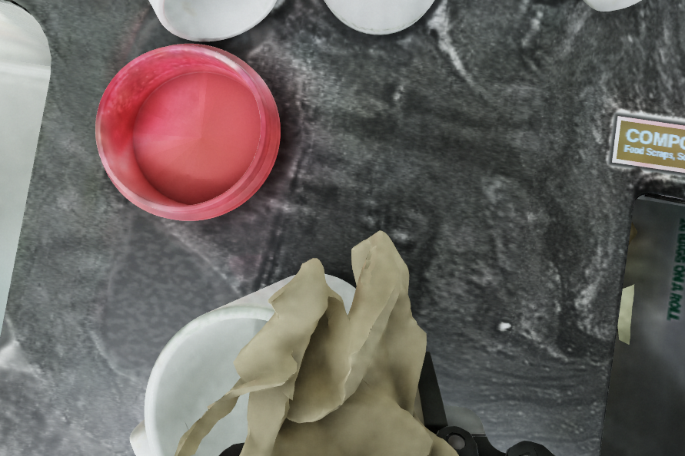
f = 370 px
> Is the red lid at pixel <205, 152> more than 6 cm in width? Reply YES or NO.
YES
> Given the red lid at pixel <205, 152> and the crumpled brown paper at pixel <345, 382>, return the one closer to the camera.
the crumpled brown paper
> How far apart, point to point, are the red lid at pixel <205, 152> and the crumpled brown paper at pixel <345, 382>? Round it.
18 cm
